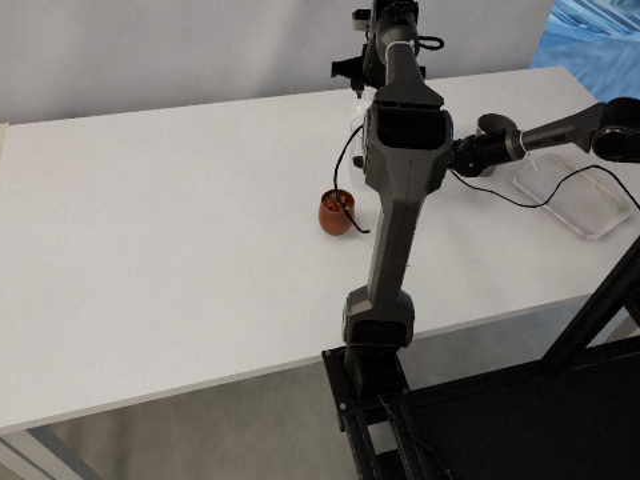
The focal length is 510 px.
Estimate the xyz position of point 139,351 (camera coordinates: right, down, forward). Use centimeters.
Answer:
(-30.2, 18.6, 86.4)

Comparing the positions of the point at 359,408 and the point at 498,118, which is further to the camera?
the point at 498,118

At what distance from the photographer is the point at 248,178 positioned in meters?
1.140

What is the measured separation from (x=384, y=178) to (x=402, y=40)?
0.211 meters

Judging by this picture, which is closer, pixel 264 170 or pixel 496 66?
pixel 264 170

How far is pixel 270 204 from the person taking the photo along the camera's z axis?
109.0 centimetres

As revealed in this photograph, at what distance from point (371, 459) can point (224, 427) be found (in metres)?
0.888

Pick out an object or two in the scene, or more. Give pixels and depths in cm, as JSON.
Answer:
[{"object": "white tray", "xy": [596, 204], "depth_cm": 112.1}, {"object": "reddish-brown cup", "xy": [339, 219], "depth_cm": 98.3}]

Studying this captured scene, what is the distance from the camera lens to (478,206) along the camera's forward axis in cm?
110.9

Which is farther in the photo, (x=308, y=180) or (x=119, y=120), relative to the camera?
(x=119, y=120)

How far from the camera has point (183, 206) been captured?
1.079m

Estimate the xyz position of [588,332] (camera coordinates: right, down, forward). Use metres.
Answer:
(0.402, 0.139, 0.744)

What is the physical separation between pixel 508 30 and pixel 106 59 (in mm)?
1066

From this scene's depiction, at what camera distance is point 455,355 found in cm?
170.2

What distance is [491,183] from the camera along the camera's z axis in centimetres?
115.7

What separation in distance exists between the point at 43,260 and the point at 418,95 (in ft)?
2.545

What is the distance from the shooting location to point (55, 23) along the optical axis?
44.47 inches

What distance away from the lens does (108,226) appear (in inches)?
40.86
